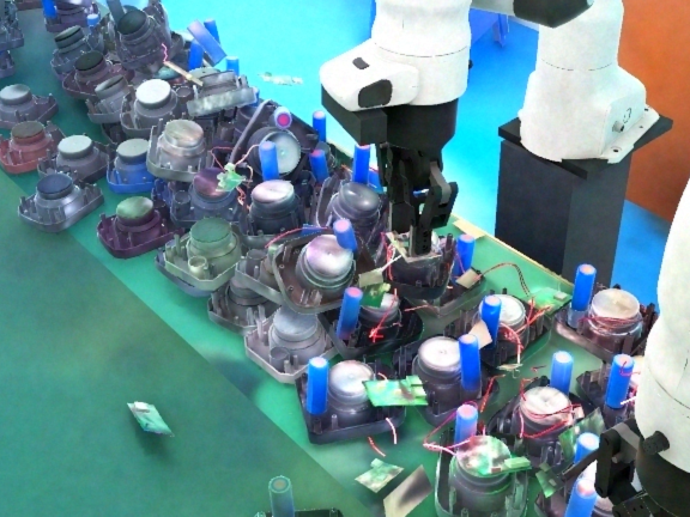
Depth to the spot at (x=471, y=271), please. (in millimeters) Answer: 1153 millimeters.
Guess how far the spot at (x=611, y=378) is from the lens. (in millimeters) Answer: 994 millimeters.
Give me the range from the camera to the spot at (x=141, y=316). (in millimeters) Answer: 1203 millimeters.
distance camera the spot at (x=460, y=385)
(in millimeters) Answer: 1056 millimeters.
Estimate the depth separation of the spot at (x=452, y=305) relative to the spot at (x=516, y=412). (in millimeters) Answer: 158 millimeters.
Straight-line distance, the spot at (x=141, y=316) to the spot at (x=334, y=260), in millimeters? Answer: 281 millimeters.
